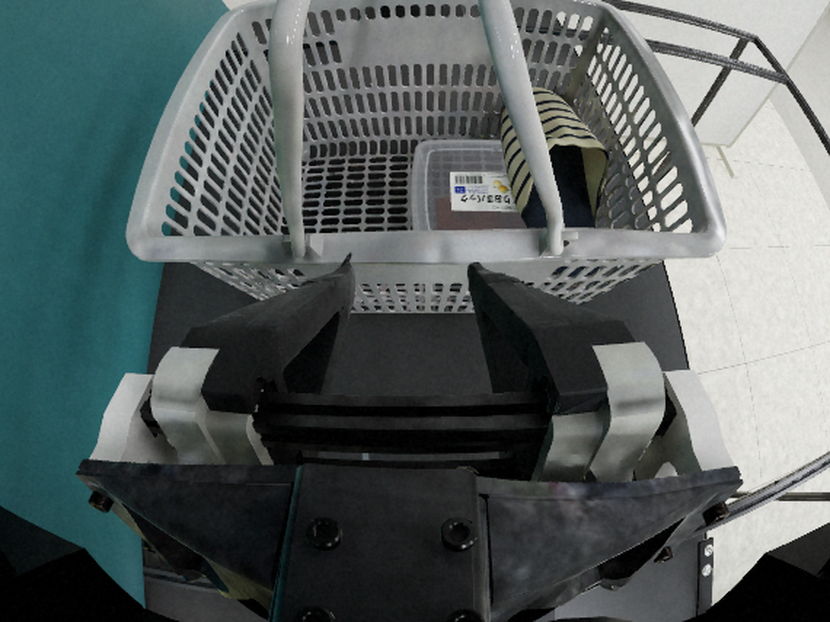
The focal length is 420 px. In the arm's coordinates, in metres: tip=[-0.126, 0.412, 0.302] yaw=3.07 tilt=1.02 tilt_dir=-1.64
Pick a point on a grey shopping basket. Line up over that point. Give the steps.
Grey shopping basket: at (411, 246)
Going straight down, the gripper lands at: (420, 388)
Offset right in the image: about -0.003 m
Offset up in the image: about 0.049 m
Image right, in the arm's axes = (cos(yaw), sin(yaw)) = (cos(3.07), sin(3.07)) = (-0.997, 0.072)
Image up, in the arm's axes = (-sin(yaw), cos(yaw)) = (-0.072, -0.997)
Move = offset right * image right + offset up * image up = -0.003 * (-0.997, 0.072) + 0.049 * (-0.072, -0.997) = (-0.001, -0.049) m
Goal = tip + move = (-0.126, 0.412) + (-0.001, -0.049) = (-0.127, 0.363) m
Distance to move = sqrt((-0.001)^2 + (-0.049)^2) = 0.049 m
Already lined up (within 0.02 m)? 0.049 >= 0.02, so no
